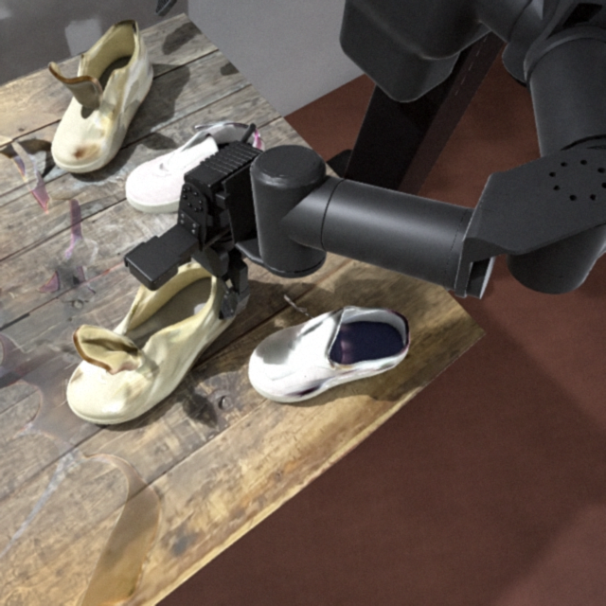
**Question:** In this picture, how far from the camera is the beige sneaker @ 111,97 in m?
**Answer:** About 0.89 metres.

**Question:** Who is nearer to the camera, the point at 308,390 or the point at 373,147?
**Answer:** The point at 308,390.

**Question:** How far off is the point at 425,534 from whoever took this picture in m?
**Answer:** About 1.60 metres.

**Question:** Give me the depth of the point at 288,343. Give it in m.
**Answer:** About 0.78 metres.

**Question:** Estimate depth: the point at 401,555. Give it in m.
**Answer:** About 1.57 metres.

